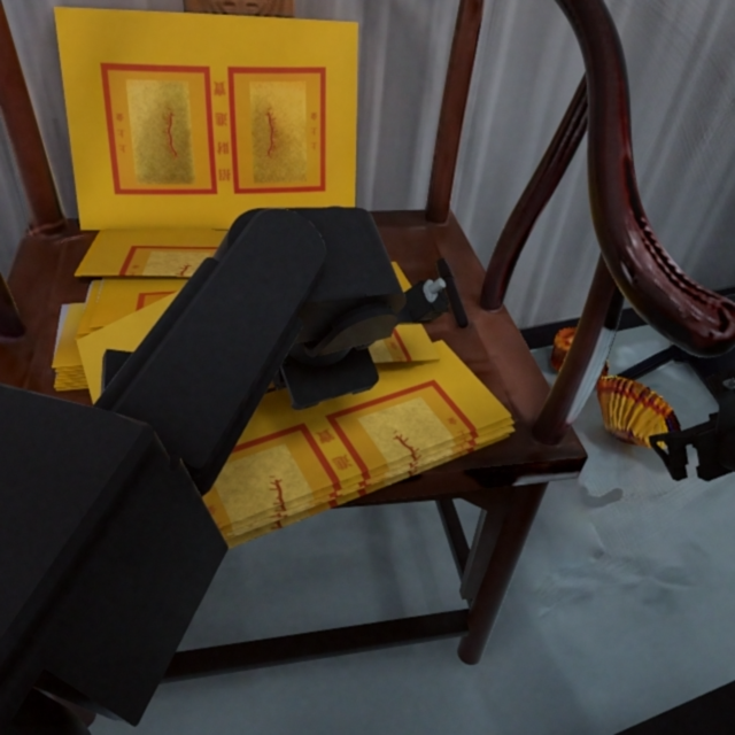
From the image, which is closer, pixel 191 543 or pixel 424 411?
pixel 191 543

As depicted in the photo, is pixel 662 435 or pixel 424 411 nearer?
pixel 424 411

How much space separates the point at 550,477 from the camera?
0.604 m

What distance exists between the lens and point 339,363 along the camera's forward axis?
455 millimetres

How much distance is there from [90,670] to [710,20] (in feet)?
4.080

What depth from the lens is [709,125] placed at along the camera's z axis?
1.196m

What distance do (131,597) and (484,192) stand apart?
1005 mm

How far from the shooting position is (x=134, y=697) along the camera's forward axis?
0.769ft

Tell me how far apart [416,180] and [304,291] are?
2.559 ft

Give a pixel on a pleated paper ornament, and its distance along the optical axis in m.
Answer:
(651, 415), 1.124 m

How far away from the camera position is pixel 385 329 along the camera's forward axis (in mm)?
390

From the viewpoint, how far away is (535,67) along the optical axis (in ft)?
3.231

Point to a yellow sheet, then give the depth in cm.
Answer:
[278, 525], 51.0 cm

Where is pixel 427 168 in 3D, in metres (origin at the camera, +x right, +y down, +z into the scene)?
(0.096, -0.319, 1.034)

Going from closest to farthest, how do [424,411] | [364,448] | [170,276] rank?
[364,448], [424,411], [170,276]

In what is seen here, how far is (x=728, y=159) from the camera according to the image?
4.178ft

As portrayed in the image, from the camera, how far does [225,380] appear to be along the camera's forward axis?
0.274m

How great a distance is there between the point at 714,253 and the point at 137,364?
4.937 ft

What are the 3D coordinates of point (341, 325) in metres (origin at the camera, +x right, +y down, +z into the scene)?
(-0.015, -0.024, 0.364)
